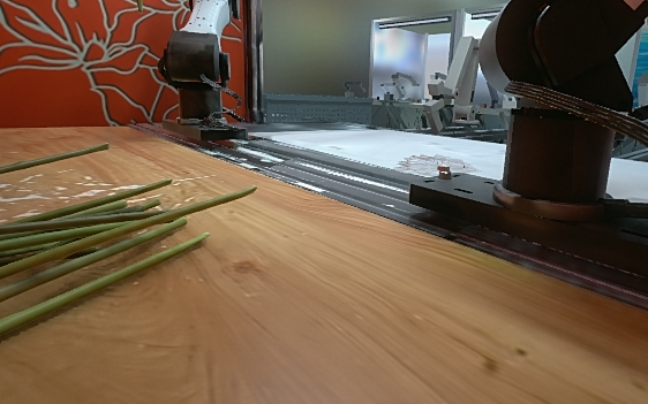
Input: For this photo, is the spot at pixel (92, 256) or the spot at pixel (242, 321) closer to the camera?
Output: The spot at pixel (242, 321), by the look of it.
Input: What is the true 3D distance from the spot at pixel (634, 188) to the spot at pixel (534, 229)?
Output: About 28.4 cm.
Input: Is the spot at pixel (534, 229) less than 10 cm away from where the picture was taken? Reply YES or NO.
Output: NO
Input: How far does the camera sit from the spot at pixel (324, 350)?
Output: Depth: 14.8 cm.
